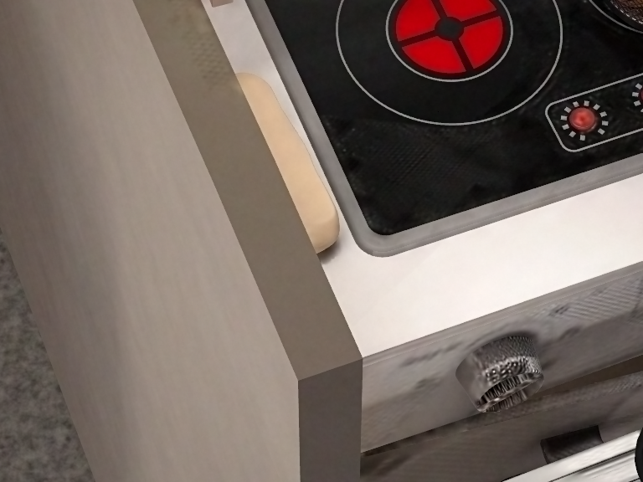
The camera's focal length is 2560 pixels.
1. How far does the grey stove knob seen at (509, 373) lie from the point of view of this shot (meters)? Roughly is fine. Answer in JSON.
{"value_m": 1.18}
2. the depth at point (120, 26) (meters)? Roughly is fine. Answer in JSON.
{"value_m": 1.13}
3. The grey stove knob seen at (509, 373) from point (398, 370), distance (meters)? Roughly is fine. Answer in JSON.
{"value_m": 0.05}
4. In this image, is point (403, 173) over 2 m away from the camera? Answer in JSON.
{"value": false}
5. So how far away from us is point (607, 31) in this picture (meters)? Roughly is fine. Answer in JSON.
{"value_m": 1.22}
6. What is the Euclidean distance between point (403, 173) and point (120, 26) (meters)? Roughly is fine. Answer in JSON.
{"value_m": 0.15}
7. Could you estimate how far point (398, 370) is from the camera (meters)? Roughly is fine. Answer in JSON.
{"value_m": 1.17}
